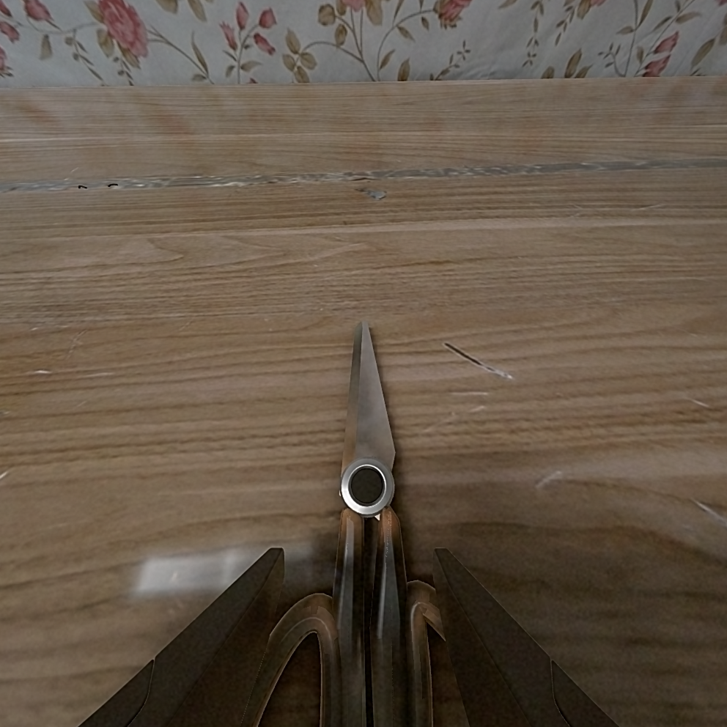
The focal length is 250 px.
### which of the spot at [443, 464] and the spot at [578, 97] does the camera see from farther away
The spot at [578, 97]

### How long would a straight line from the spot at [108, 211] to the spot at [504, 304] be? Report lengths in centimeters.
31.2 cm

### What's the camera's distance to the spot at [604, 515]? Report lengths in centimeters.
9.9 cm

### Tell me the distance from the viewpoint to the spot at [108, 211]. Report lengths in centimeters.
21.2 cm

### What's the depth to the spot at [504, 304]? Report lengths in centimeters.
15.6 cm

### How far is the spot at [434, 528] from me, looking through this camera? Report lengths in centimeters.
9.9 cm

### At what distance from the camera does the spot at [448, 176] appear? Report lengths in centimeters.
23.2 cm

